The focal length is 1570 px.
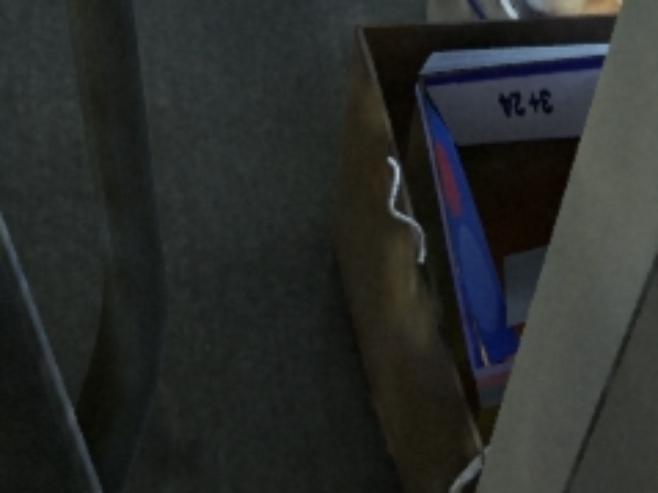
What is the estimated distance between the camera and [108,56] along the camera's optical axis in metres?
0.383

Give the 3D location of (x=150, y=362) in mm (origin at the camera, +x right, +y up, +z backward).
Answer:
(-46, -31, -424)

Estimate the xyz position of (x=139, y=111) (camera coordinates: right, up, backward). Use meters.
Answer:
(-0.044, 0.032, -0.392)

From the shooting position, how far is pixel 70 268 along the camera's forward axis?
1.330m

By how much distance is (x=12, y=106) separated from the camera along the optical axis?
1428 mm

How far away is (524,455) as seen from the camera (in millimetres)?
841

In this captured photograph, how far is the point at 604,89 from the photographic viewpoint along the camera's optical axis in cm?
66.7

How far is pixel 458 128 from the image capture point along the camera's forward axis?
1.172m

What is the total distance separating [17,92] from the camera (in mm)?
1438

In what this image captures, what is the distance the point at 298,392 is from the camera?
1.272 metres

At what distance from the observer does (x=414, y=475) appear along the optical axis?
1.175 metres
